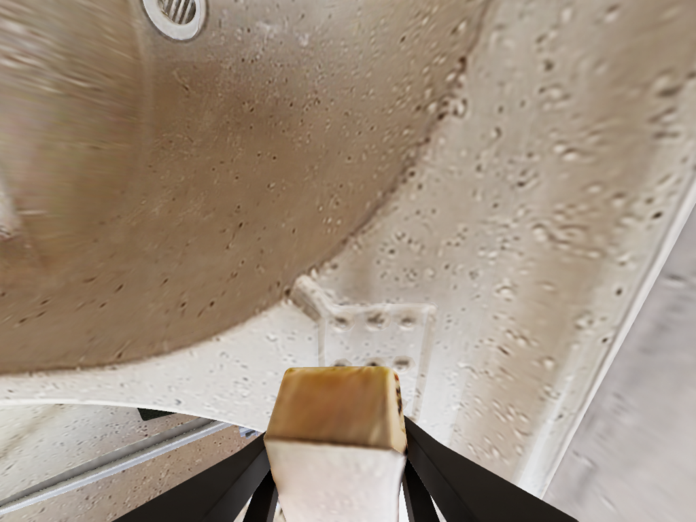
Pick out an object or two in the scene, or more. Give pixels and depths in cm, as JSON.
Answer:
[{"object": "long light-grey rod", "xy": [102, 463], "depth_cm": 35.5}]

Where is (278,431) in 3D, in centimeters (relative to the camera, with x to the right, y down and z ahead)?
(-2.2, 5.4, 9.3)

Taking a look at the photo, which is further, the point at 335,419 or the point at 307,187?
the point at 307,187

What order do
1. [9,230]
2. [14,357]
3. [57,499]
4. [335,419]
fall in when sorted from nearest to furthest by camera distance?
[335,419], [14,357], [9,230], [57,499]

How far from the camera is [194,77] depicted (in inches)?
11.67

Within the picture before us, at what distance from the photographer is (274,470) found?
0.102 meters

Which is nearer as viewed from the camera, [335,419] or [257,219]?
[335,419]

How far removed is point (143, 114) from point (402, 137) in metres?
0.284

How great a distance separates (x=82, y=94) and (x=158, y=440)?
394 mm

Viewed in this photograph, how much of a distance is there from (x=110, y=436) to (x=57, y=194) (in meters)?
0.400

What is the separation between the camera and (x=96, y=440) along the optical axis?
423mm

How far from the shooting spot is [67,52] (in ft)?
0.724

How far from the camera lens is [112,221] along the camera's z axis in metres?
0.261

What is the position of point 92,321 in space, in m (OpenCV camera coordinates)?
(-0.164, 0.039, 0.188)

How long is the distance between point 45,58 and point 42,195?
9.6cm

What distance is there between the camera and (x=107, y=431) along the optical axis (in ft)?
1.410

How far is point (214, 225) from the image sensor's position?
257 millimetres

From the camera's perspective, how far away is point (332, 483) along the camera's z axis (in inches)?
4.01
